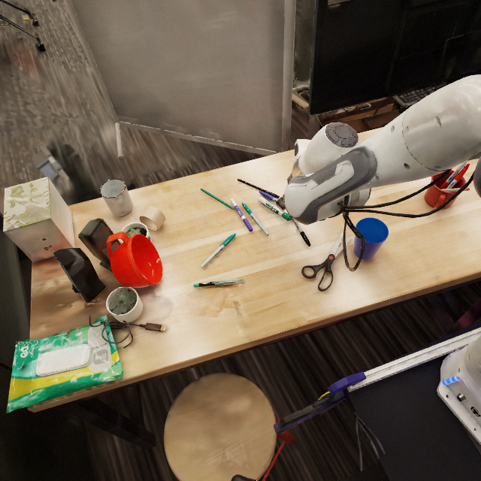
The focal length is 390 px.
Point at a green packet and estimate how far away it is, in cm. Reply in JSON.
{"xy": [86, 360], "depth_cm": 91.1}
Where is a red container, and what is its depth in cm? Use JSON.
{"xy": [147, 269], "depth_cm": 107.7}
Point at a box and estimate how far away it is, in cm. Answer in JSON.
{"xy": [37, 212], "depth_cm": 102.2}
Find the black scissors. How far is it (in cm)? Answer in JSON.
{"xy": [334, 254], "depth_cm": 105.8}
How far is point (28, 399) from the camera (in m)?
0.860
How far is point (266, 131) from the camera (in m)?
2.255
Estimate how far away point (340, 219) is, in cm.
113.4
